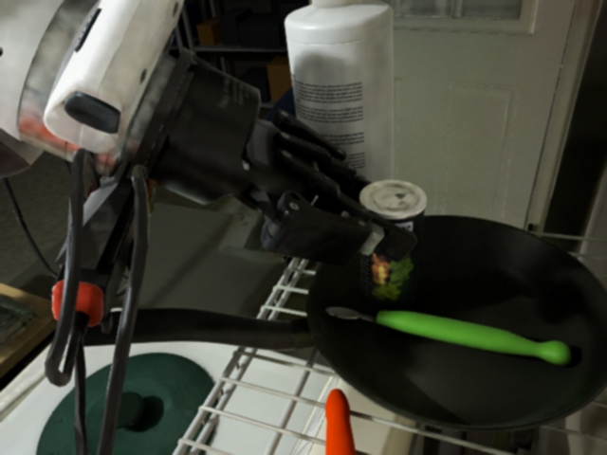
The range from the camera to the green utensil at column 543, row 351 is 12 in.
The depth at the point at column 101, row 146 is 9 in.
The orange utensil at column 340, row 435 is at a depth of 11 in.
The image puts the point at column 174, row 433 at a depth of 25 in.
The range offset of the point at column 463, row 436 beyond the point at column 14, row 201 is 44 in.
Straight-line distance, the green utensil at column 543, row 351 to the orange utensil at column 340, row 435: 6 in.
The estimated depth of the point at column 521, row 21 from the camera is 52 in.
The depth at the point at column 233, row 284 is 88 in.
